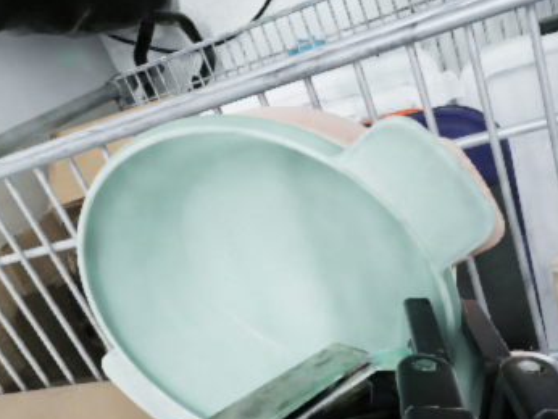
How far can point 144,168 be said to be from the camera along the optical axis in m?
0.176

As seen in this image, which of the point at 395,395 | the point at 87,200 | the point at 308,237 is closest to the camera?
the point at 395,395

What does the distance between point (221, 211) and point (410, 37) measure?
3.42 inches

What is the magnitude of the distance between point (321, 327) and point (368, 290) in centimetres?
2.7

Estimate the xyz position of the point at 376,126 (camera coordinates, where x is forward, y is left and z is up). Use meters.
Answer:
(0.130, -0.022, 0.019)

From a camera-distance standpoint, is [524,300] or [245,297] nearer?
[245,297]

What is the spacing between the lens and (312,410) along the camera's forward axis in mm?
103

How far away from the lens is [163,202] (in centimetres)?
19.7

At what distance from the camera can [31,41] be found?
3.039 ft

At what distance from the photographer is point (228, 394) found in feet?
0.695

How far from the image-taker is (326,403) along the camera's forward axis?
0.345 ft

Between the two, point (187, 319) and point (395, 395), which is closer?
point (395, 395)

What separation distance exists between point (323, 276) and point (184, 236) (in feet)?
0.171

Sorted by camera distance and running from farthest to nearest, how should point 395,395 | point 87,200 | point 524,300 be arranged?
point 524,300 → point 87,200 → point 395,395

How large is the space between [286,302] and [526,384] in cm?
11.2

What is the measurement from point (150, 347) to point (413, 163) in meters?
0.125

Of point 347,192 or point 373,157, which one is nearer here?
point 373,157

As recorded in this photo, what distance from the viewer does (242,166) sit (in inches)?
7.45

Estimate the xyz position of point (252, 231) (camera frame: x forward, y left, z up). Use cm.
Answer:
(20.2, 0.9, -0.8)

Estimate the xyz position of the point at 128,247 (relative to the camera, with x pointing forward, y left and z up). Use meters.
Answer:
(0.198, 0.051, -0.013)

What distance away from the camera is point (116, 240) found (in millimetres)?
195

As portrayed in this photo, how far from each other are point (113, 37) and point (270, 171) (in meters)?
0.929

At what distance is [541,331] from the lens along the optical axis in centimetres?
23.5
